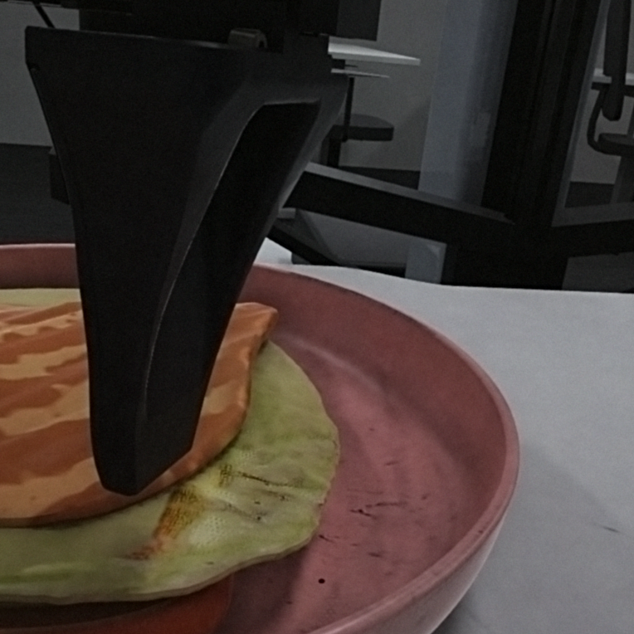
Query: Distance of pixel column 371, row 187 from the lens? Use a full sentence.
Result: The range from the camera to pixel column 371, row 187 is 58.5cm.
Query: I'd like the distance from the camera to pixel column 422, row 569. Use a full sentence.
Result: The picture puts pixel column 422, row 569 at a depth of 17.1cm.
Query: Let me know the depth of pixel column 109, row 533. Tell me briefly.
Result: Pixel column 109, row 533 appears at a camera distance of 14.6cm.
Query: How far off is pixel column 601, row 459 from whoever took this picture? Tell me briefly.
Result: Measured from the camera, pixel column 601, row 459 is 24.8cm away.
